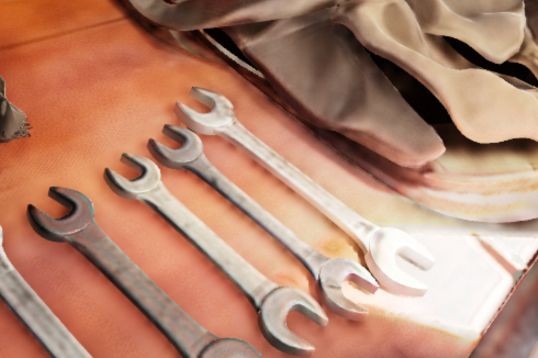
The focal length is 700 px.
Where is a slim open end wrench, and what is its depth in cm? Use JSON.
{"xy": [323, 268], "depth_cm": 33.0}
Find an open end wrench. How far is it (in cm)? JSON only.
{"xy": [378, 244], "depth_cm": 35.4}
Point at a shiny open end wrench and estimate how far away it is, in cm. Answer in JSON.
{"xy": [69, 355], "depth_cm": 25.5}
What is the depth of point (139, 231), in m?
0.32
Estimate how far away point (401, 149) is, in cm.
39.4
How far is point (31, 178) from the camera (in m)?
0.32
